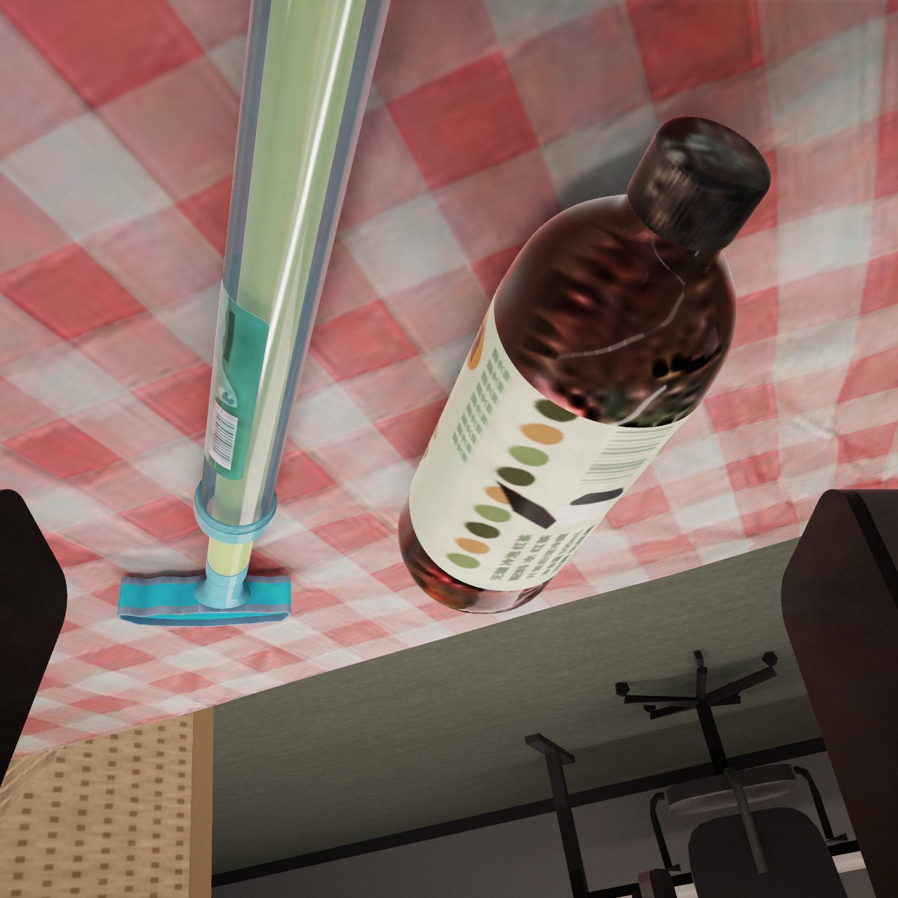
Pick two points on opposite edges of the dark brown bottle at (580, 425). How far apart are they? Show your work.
Physical size ≈ 6.2 cm
Edges: (465, 359), (648, 465)
Size in pixels = sqrt((648 - 465)^2 + (465 - 359)^2) = 211 px
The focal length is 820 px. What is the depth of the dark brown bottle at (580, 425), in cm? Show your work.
Depth = focal length * physical size / size in pixels = 820 * 6.2 / 211 = 24.1 cm
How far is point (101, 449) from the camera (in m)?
0.302
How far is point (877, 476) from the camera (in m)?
0.412
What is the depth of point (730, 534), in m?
0.446
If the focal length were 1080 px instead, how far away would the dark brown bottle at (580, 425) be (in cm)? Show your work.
Depth = focal length * physical size / size in pixels = 1080 * 6.2 / 211 = 31.7 cm
